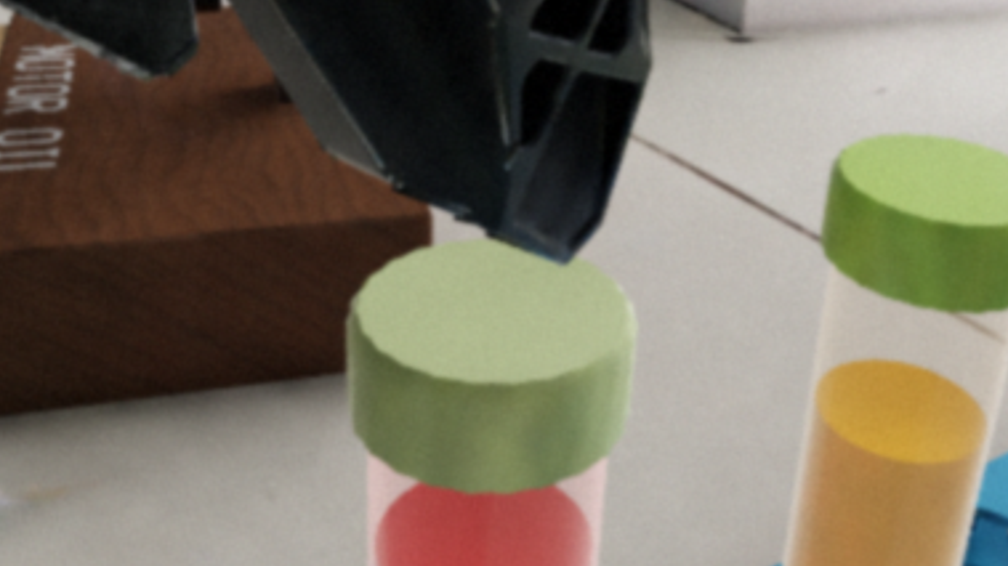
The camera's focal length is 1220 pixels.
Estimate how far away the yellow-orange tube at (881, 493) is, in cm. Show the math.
Actual size ~ 2.7 cm
Endpoints: (795, 474), (972, 514)
Size in the image = sqrt((972 - 795)**2 + (514 - 474)**2) = 181 px
Depth = focal length * actual size / size in the image = 1220 * 2.7 / 181 = 18.2 cm
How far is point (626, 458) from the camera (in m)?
0.300
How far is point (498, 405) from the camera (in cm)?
12.3
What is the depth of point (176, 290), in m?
0.299
